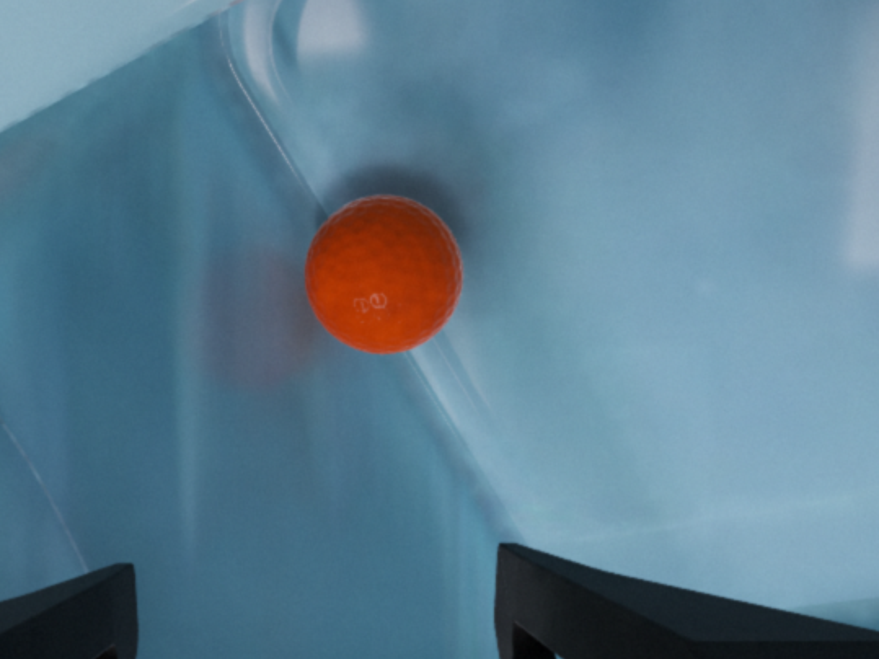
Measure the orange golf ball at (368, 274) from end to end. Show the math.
True span ~ 4.2 cm
Edges: (304, 274), (463, 274)
Span in pixels = 463 - 304 = 159 px
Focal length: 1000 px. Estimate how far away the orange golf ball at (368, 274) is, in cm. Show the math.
Distance from the camera = focal length * true span / span in pixels = 1000 * 4.2 / 159 = 26.4 cm
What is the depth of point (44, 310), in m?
0.20
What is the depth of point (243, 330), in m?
0.26
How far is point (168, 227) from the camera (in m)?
0.24
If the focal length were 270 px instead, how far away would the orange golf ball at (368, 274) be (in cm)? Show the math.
Distance from the camera = focal length * true span / span in pixels = 270 * 4.2 / 159 = 7.1 cm
